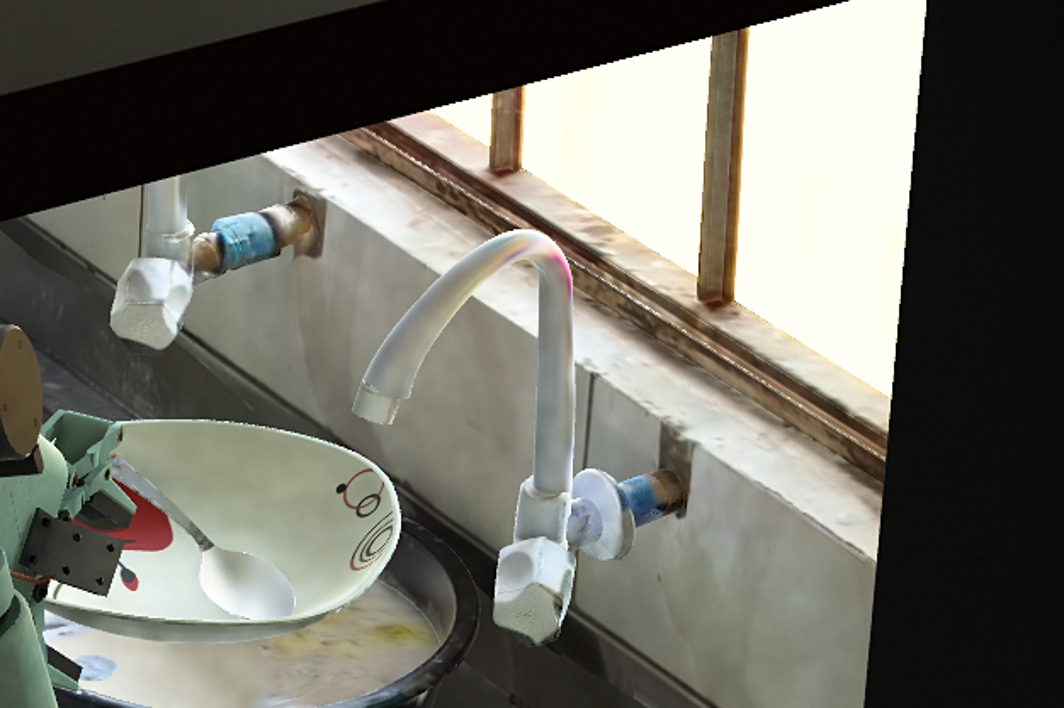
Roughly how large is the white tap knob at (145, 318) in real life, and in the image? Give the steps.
Real span: about 5.7 cm
Opposite edges: (134, 353), (164, 258)
Span in pixels = sqrt((164 - 134)^2 + (353 - 258)^2) = 100 px
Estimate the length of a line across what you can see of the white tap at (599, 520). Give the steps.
Real span: about 4.8 cm
Opposite edges: (599, 470), (599, 559)
Span in pixels = 559 - 470 = 89 px
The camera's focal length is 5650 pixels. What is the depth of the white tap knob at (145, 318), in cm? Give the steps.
Depth = focal length * real span / span in pixels = 5650 * 5.7 / 100 = 322.1 cm
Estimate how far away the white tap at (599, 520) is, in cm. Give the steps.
Depth = focal length * real span / span in pixels = 5650 * 4.8 / 89 = 304.7 cm
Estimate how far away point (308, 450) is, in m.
2.882
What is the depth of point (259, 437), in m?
2.891
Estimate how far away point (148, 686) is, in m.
3.107
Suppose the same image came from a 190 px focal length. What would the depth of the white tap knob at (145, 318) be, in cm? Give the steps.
Depth = focal length * real span / span in pixels = 190 * 5.7 / 100 = 10.8 cm
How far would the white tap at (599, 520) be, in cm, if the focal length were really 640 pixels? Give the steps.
Depth = focal length * real span / span in pixels = 640 * 4.8 / 89 = 34.5 cm
